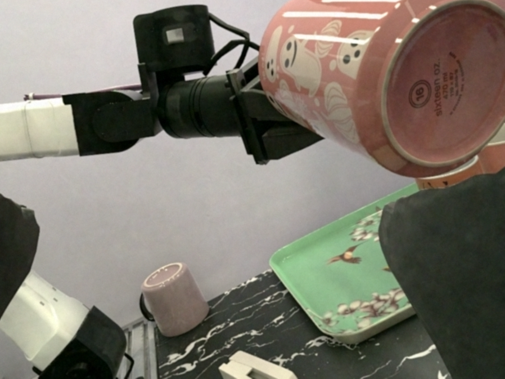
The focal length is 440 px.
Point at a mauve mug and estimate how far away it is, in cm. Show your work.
Location: (170, 299)
Opposite edges: (155, 271), (187, 332)
Size in pixels = sqrt((187 - 155)^2 + (332 - 271)^2) = 69 px
Physical size ≈ 11.3 cm
Depth = focal length * physical size / size in pixels = 440 * 11.3 / 69 = 72.1 cm
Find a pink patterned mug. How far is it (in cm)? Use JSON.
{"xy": [409, 40], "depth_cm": 17.4}
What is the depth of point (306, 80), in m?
0.218
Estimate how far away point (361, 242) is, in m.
0.710
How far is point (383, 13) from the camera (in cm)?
17.5
